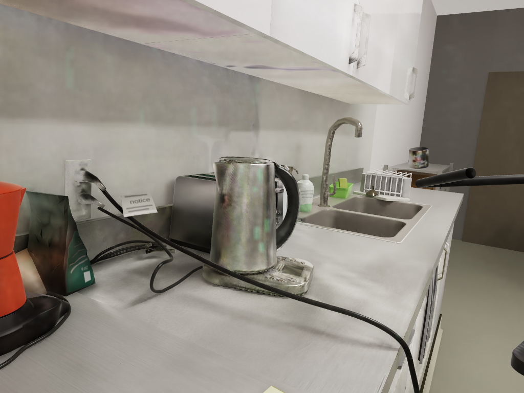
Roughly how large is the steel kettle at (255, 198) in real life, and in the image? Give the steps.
True span ≈ 23.2 cm
Edge pixels: (253, 273), (257, 158)
Span in the image = √((257 − 253)² + (273 − 158)²) = 115 px
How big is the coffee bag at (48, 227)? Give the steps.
True span ≈ 19.4 cm
Edge pixels: (36, 191), (72, 293)
Span in the image = √((72 − 36)² + (293 − 191)²) = 108 px
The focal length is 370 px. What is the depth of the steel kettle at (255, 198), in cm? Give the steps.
Depth = focal length × true span / span in the image = 370 × 23.2 / 115 = 74.6 cm
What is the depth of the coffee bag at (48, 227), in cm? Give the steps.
Depth = focal length × true span / span in the image = 370 × 19.4 / 108 = 66.5 cm
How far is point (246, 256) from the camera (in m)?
0.742
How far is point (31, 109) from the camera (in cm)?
68.1
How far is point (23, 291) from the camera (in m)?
0.534
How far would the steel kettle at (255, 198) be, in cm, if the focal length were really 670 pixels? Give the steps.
Depth = focal length × true span / span in the image = 670 × 23.2 / 115 = 135.2 cm
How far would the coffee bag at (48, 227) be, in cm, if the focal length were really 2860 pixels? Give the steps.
Depth = focal length × true span / span in the image = 2860 × 19.4 / 108 = 513.7 cm
